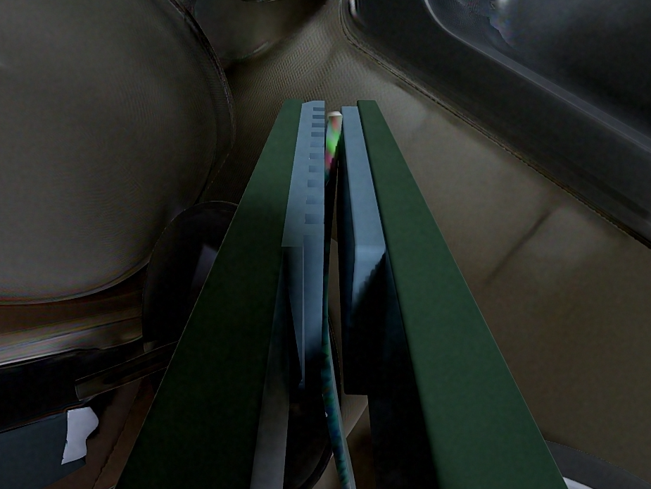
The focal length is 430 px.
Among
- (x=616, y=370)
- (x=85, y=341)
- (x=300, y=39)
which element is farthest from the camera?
(x=85, y=341)

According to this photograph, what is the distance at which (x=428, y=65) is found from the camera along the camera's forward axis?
0.286m

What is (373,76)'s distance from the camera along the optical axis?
31.4cm

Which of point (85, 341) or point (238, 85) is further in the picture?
point (85, 341)

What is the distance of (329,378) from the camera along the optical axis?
0.084 metres

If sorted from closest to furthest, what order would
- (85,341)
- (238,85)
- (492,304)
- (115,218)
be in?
(492,304) → (115,218) → (238,85) → (85,341)

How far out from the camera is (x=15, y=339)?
39.4cm

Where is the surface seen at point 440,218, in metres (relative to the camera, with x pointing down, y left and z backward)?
(-0.018, -0.078, -0.291)

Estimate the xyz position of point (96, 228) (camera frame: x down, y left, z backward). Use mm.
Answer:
(-12, 174, -323)

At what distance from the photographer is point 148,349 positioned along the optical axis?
14.50 inches

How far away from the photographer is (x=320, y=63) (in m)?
0.343

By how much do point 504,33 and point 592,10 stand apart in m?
0.063

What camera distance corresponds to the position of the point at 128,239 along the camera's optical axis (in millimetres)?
339

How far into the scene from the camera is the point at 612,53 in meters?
0.320

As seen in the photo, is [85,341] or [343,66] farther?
[85,341]

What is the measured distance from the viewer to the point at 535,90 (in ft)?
0.811

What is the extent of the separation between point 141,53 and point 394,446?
326mm

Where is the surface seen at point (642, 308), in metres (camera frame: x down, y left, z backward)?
(0.033, -0.166, -0.226)

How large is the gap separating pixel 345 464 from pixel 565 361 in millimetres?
201

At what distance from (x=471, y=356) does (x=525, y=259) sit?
0.838ft

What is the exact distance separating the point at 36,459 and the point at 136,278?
1.370 ft

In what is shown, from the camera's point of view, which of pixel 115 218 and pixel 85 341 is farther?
pixel 85 341

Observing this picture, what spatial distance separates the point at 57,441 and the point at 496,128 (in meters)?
0.802
